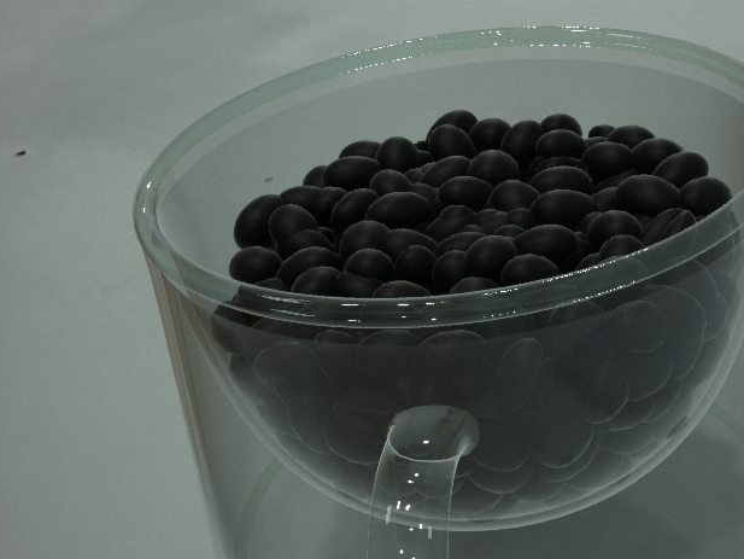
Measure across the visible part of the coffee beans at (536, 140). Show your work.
Real span ≈ 1.4 cm
Edge pixels: (500, 147), (582, 133)
Apparent span = √((582 - 500)² + (147 - 133)²) = 83 px
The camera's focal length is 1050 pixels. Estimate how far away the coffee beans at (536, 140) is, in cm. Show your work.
Distance = focal length · real span / apparent span = 1050 · 1.4 / 83 = 17.7 cm
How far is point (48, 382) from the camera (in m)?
0.245
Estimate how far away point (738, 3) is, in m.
0.397
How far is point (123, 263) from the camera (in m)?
0.290
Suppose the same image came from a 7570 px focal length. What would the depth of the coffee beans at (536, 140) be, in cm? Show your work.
Distance = focal length · real span / apparent span = 7570 · 1.4 / 83 = 127.7 cm
